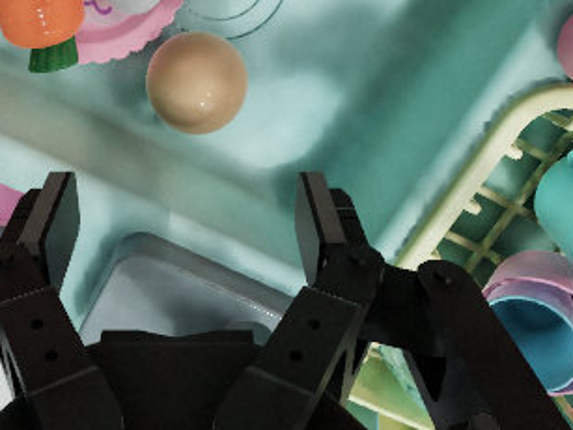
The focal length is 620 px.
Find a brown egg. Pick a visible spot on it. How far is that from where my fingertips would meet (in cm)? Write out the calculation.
Where the fingertips would meet: at (187, 197), depth ≈ 19.1 cm
Brown egg: at (206, 81), depth ≈ 24.1 cm
Ahead = object depth − fingertip depth = 24.1 − 19.1 = 5.0 cm
Right of the fingertips ≈ 0.6 cm
Down from the fingertips ≈ -3.9 cm
Straight-line distance = √(ahead² + right² + down²) = √(5.0² + 0.6² + (-3.9)²) = 6.4 cm
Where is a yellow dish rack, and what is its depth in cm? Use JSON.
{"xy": [508, 126], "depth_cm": 21.7}
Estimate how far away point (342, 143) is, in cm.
29.2
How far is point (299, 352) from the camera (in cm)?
11.4
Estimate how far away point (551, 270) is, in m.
0.247
